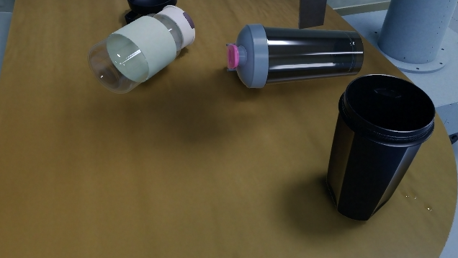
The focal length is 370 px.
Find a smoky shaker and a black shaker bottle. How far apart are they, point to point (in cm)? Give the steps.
Smoky shaker: at (291, 47), depth ≈ 52.0 cm
Black shaker bottle: at (359, 150), depth ≈ 33.4 cm
Difference across the image ≈ 13.1 cm
Depth difference = 52.0 − 33.4 = 18.6 cm
Distance = √(difference across the image² + depth difference²) = √(13.1² + 18.6²) = 22.8 cm
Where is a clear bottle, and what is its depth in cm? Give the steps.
Location: (151, 39)
Opposite edges: (96, 78), (176, 25)
Apparent span = √((176 − 96)² + (78 − 25)²) = 96 px
Real span ≈ 13.7 cm
Distance = focal length × real span ÷ apparent span = 370 × 13.7 ÷ 96 = 52.8 cm
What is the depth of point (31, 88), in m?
0.54
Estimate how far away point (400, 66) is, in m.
1.07
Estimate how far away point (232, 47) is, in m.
0.50
